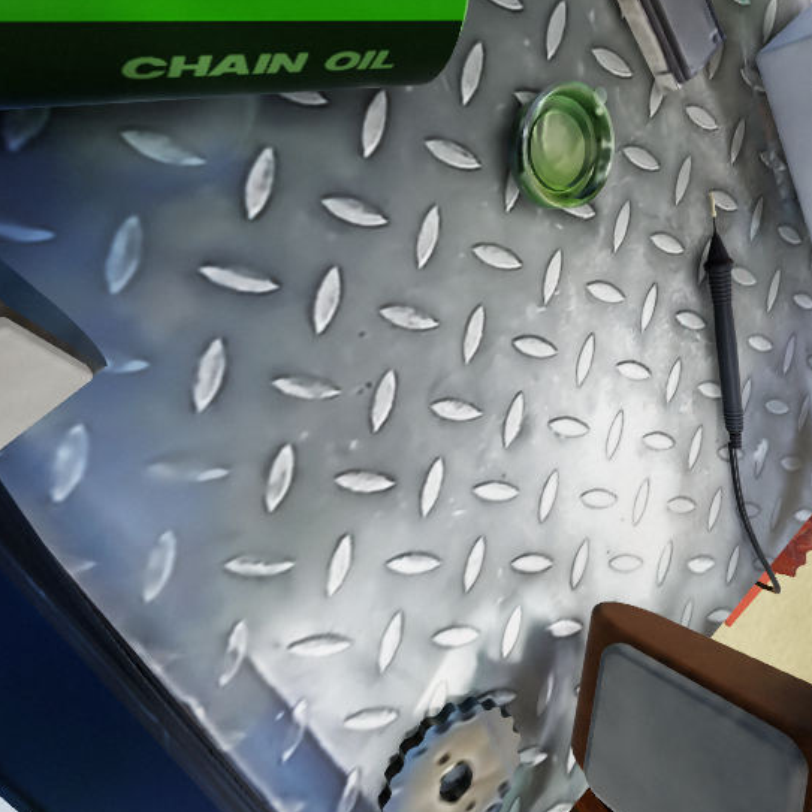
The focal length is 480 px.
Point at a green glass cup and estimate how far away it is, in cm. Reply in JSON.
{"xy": [557, 121], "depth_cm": 20.7}
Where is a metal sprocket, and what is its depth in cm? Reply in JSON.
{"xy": [492, 749], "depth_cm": 22.8}
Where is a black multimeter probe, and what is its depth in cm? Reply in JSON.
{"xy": [720, 286], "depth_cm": 25.2}
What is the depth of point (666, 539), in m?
0.272
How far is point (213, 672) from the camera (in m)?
0.176
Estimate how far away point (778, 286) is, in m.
0.289
